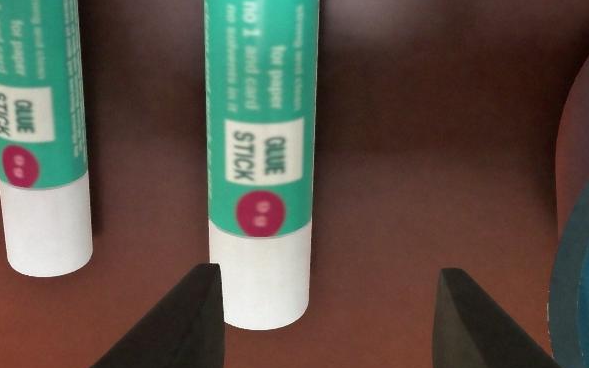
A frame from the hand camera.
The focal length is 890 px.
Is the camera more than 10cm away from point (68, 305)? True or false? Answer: True.
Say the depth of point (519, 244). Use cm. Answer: 21.2cm.
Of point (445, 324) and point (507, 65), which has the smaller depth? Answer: Point (445, 324).
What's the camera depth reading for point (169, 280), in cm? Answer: 22.0cm.
